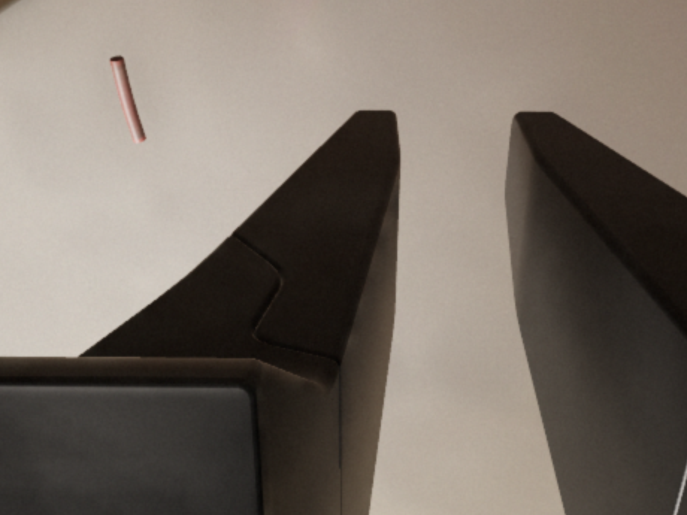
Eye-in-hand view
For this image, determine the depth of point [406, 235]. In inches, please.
It's roughly 7.1 in from the lens.
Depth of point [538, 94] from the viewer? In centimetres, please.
I'd say 16.5 cm.
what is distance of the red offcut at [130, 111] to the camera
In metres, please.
Looks like 0.166 m.
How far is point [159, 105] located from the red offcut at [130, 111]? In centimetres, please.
I'd say 0.6 cm.
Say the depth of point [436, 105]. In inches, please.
Close to 6.6 in.
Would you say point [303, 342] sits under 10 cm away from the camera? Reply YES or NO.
YES
